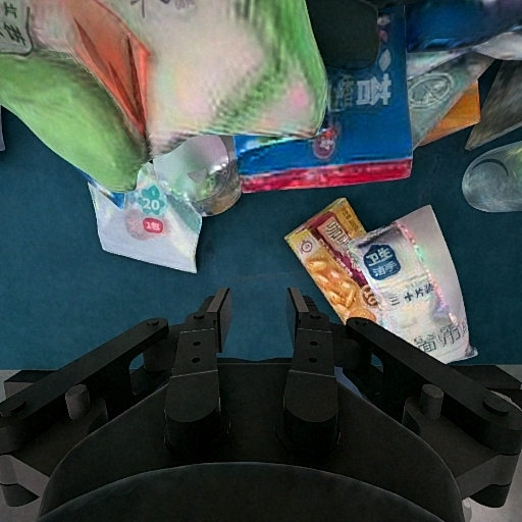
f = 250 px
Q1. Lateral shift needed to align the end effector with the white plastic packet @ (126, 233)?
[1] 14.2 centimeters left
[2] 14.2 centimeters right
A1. [1] 14.2 centimeters left

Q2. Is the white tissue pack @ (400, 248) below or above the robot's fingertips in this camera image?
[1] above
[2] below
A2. [1] above

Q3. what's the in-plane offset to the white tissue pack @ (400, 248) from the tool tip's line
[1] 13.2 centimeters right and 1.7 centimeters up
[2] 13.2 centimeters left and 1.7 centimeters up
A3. [1] 13.2 centimeters right and 1.7 centimeters up

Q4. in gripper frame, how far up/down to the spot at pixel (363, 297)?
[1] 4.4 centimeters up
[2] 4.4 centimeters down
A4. [2] 4.4 centimeters down

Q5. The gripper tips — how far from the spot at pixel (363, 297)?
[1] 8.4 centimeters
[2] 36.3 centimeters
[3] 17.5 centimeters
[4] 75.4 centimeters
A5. [3] 17.5 centimeters

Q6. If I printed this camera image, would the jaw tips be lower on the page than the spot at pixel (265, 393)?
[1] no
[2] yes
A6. [1] no

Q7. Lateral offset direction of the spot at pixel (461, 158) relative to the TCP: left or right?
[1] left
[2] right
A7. [2] right

